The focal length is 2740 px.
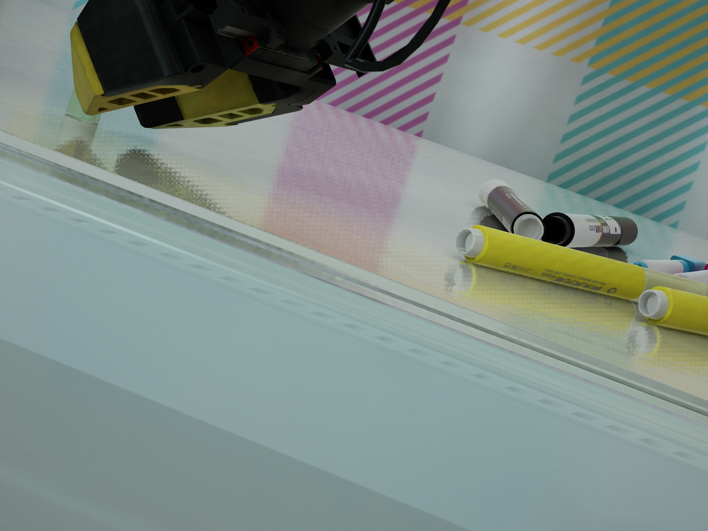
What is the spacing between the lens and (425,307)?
939mm

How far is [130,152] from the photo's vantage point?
1104mm

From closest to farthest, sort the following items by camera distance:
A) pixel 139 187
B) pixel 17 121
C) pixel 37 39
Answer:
pixel 139 187 → pixel 17 121 → pixel 37 39

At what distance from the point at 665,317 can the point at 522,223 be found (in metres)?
0.164

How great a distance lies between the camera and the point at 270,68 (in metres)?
1.101

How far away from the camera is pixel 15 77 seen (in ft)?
4.122

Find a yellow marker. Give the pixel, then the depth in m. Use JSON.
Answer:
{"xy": [497, 254], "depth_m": 1.111}

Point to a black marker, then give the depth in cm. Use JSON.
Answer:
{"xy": [501, 202], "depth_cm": 131.5}

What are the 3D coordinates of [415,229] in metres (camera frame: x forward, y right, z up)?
(1.167, 0.026, 0.015)

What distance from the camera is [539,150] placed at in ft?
5.614

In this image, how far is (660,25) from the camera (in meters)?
1.686

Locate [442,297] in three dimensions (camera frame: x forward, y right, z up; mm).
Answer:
(971, 31, -11)

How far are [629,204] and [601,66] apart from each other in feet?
0.289

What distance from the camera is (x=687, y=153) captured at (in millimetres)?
1678

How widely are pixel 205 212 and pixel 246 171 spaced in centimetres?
17.5

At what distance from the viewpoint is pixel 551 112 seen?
5.606 ft

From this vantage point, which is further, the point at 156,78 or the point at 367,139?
the point at 367,139

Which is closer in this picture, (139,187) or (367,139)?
(139,187)

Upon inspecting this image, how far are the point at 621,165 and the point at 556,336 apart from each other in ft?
2.412
